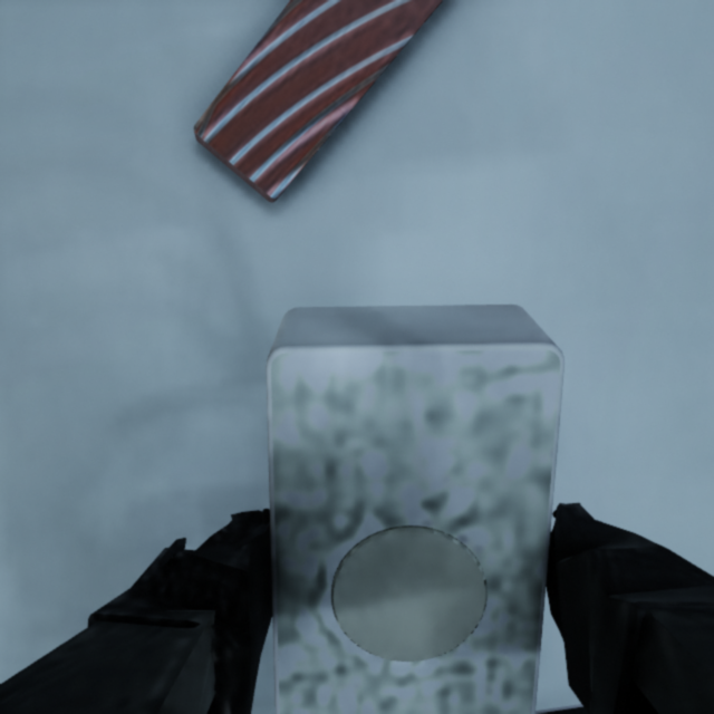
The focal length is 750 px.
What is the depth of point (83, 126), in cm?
17.8
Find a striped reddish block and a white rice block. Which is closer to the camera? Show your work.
Striped reddish block: pixel (324, 61), depth ≈ 16.2 cm
White rice block: pixel (404, 423), depth ≈ 9.1 cm
Compare the depths: 9.1 < 16.2
Closer: white rice block
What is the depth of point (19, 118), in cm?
17.7
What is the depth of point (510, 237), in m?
0.185
